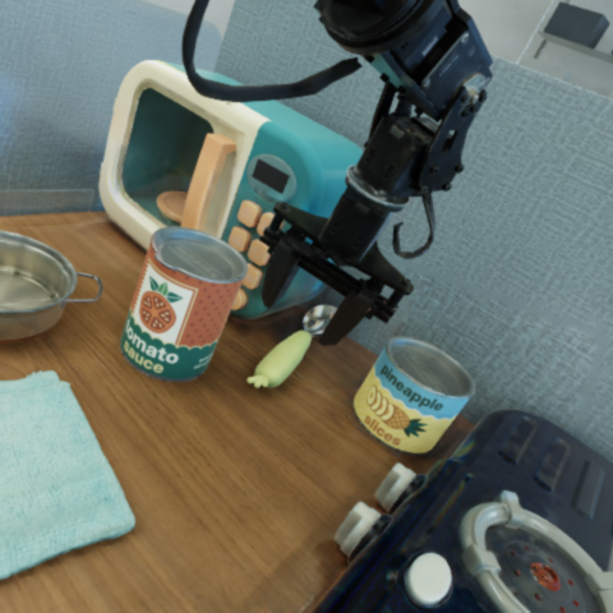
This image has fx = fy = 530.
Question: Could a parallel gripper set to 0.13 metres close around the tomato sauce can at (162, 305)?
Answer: Yes.

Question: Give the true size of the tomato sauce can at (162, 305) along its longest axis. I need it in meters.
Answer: 0.106

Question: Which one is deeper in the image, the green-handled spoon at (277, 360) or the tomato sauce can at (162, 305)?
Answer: green-handled spoon

